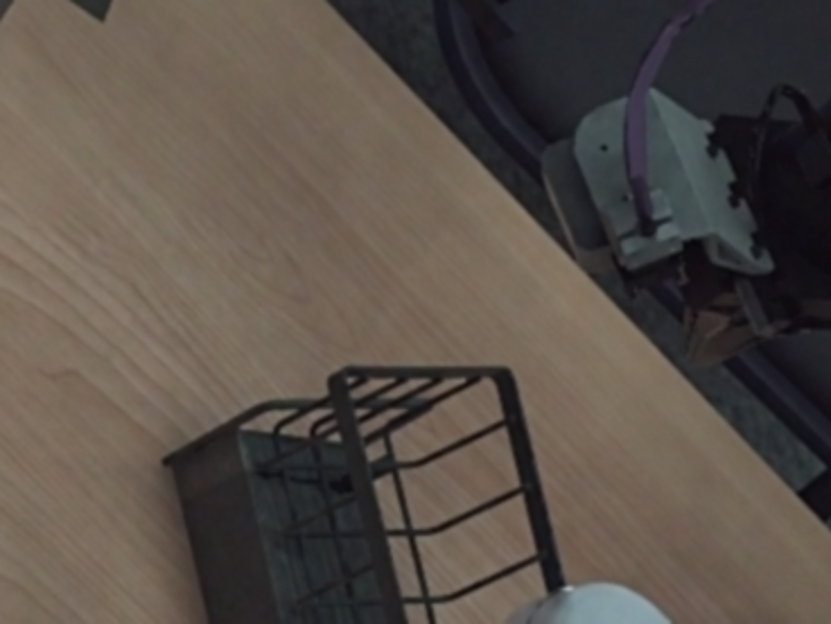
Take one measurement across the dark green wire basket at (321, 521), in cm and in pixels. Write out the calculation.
True size ≈ 13.4 cm
Edges: (190, 544), (534, 458)
Apparent size = √((534 − 190)² + (544 − 458)²) = 355 px
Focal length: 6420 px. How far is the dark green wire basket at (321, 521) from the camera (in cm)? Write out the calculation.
Distance = focal length × true size ÷ apparent size = 6420 × 13.4 ÷ 355 = 242.3 cm
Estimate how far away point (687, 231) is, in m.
2.150
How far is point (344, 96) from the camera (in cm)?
258.3
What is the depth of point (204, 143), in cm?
251.8
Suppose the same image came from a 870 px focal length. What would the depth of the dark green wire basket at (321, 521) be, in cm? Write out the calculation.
Distance = focal length × true size ÷ apparent size = 870 × 13.4 ÷ 355 = 32.8 cm
